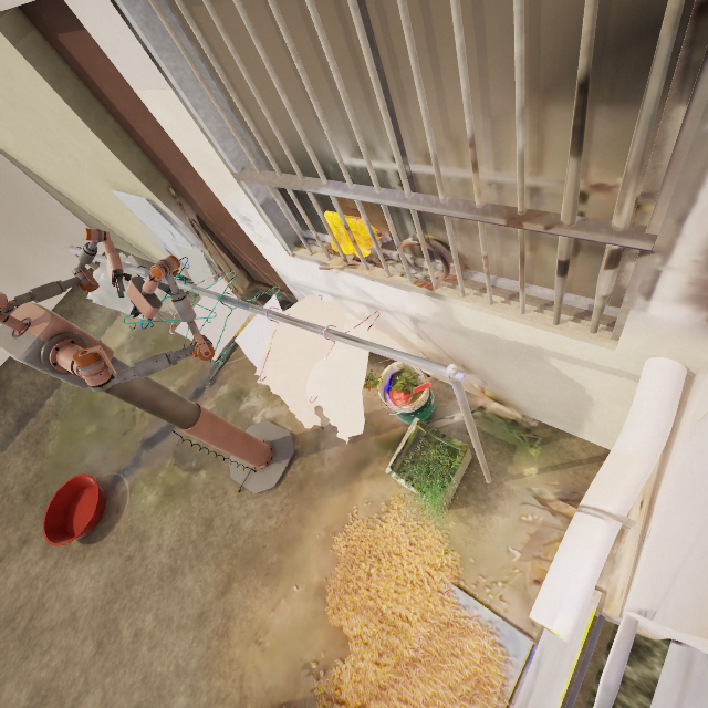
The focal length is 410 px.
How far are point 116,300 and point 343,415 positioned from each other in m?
1.740

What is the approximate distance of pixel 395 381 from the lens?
2.595 metres

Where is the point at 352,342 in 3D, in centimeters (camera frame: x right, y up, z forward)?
(-0.5, 3.8, 135.4)

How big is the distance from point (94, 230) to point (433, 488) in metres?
2.080

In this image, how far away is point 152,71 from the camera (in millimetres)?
1569

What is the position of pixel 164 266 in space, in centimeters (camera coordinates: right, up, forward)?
(-67.2, 31.2, 144.8)

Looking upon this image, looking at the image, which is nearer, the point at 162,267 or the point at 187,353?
the point at 162,267

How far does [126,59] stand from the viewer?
5.223 feet

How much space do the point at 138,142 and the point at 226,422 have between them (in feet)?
5.999

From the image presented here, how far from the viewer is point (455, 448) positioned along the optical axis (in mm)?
2386

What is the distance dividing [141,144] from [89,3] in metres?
1.200

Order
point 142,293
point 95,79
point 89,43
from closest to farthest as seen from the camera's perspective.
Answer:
point 142,293, point 89,43, point 95,79

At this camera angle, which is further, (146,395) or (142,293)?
(146,395)

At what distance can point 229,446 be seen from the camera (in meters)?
2.571

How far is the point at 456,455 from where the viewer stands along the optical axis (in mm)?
2366

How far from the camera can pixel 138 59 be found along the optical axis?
5.082 feet

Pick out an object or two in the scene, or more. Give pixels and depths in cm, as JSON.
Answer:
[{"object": "cream garment", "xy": [342, 394], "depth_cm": 155.4}, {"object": "metal drying rail", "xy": [349, 340], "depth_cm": 136.0}, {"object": "planter box", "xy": [435, 475], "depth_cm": 224.8}]

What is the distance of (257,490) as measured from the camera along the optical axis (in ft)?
9.332
